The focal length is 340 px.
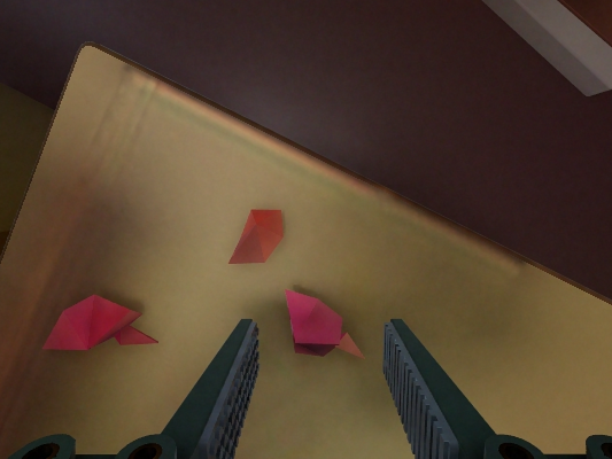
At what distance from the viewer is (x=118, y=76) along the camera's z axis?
0.161 metres

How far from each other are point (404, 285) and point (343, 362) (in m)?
0.051

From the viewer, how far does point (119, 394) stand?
0.183m

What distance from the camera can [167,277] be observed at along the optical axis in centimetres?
17.4

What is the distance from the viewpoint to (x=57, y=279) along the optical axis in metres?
0.175

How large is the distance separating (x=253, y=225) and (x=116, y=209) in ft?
0.223

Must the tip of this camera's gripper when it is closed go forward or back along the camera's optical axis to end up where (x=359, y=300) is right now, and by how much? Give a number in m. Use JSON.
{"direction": "forward", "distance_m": 0.029}

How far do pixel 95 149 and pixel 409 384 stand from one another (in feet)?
0.552

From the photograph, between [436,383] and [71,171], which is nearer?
[436,383]

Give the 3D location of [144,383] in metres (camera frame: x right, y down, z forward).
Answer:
(-0.085, 0.081, 0.182)

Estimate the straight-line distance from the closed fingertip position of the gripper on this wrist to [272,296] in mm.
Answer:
40

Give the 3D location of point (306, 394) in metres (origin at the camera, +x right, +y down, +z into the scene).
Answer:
(0.000, 0.087, 0.181)

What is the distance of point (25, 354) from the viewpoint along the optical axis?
181mm

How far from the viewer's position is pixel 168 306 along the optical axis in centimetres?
17.6

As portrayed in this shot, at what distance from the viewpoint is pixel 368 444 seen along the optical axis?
184 millimetres

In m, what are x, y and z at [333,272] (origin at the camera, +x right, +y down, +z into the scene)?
(0.014, 0.022, 0.171)

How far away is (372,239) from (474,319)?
0.067 metres

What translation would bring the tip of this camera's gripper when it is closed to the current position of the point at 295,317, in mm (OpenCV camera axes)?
(-11, -7, 18)

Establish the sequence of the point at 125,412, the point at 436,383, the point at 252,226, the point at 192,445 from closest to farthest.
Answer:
the point at 192,445, the point at 436,383, the point at 252,226, the point at 125,412

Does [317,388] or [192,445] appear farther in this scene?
[317,388]

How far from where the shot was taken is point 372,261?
0.170 metres

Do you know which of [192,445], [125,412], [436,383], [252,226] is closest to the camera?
[192,445]

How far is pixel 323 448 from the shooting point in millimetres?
185

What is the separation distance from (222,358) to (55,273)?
0.390 feet

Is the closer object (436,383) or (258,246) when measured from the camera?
(436,383)

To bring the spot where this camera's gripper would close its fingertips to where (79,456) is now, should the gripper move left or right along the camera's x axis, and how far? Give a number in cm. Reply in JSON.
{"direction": "left", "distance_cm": 5.3}

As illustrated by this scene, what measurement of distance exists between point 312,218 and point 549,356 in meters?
0.141
